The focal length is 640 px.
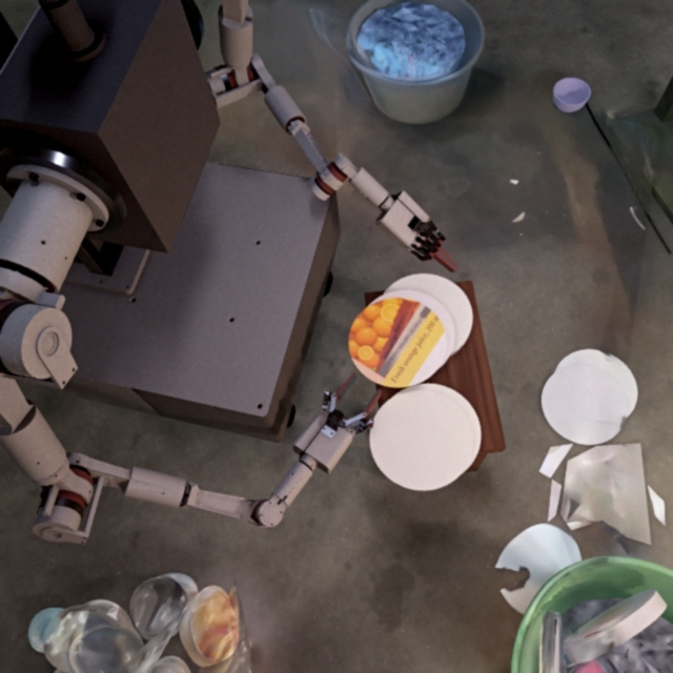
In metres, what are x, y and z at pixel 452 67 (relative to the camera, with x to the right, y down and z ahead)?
(0.323, -0.747, 1.787)

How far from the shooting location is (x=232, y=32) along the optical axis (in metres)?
1.232

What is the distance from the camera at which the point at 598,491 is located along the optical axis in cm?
150.5

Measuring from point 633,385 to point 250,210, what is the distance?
3.376 ft

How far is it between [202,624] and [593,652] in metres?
0.753

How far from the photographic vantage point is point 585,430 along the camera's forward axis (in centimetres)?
156.3

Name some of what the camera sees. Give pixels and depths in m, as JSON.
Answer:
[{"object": "white disk", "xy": [592, 360], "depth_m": 1.637}]

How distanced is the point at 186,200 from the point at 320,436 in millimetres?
502

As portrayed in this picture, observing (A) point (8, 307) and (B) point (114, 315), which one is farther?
(B) point (114, 315)

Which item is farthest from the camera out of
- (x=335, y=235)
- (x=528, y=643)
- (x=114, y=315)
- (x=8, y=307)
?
(x=335, y=235)

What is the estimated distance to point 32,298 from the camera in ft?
2.514

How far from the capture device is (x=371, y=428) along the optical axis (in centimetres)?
129.3

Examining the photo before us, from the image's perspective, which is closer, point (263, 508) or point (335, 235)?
point (263, 508)

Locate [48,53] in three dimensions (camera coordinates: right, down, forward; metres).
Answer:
(-0.366, -0.361, 0.819)

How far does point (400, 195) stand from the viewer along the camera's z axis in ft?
4.363

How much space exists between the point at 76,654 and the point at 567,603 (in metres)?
1.023

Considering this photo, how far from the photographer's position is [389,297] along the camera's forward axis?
1389 millimetres

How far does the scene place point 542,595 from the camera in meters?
1.188
